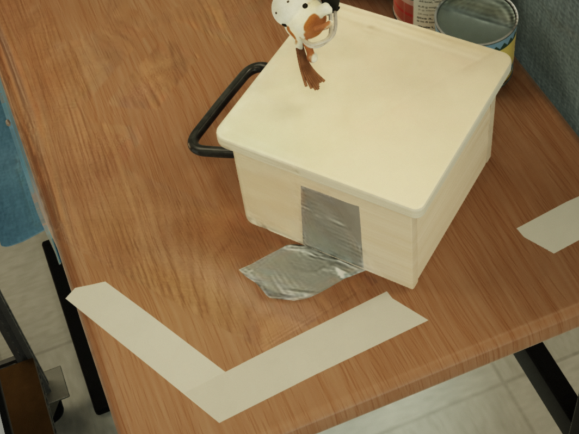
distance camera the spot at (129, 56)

912 millimeters.

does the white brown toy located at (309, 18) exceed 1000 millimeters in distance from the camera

No.

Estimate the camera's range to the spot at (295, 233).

771 millimeters.

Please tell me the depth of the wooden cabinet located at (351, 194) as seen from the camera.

683 millimeters.

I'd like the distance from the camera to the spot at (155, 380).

722 millimeters.

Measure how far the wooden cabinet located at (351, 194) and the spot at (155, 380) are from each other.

179 millimeters.

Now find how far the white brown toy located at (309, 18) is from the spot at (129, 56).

267 millimeters.

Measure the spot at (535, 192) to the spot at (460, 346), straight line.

141 millimeters.

